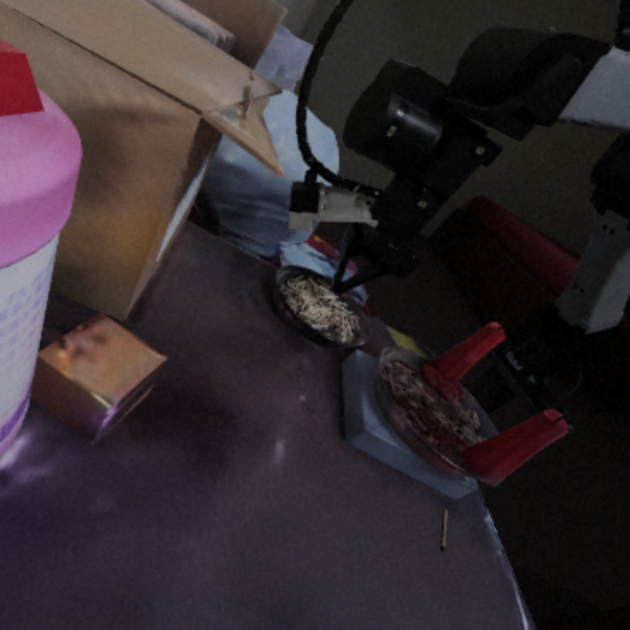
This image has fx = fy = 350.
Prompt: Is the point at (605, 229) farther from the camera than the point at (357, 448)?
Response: yes

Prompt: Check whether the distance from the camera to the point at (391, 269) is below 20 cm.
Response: no

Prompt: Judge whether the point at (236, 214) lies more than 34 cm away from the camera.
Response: yes

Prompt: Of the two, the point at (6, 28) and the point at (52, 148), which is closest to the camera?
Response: point at (52, 148)

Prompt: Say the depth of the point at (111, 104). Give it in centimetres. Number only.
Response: 17.4

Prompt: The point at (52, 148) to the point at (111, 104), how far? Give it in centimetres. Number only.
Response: 11.8

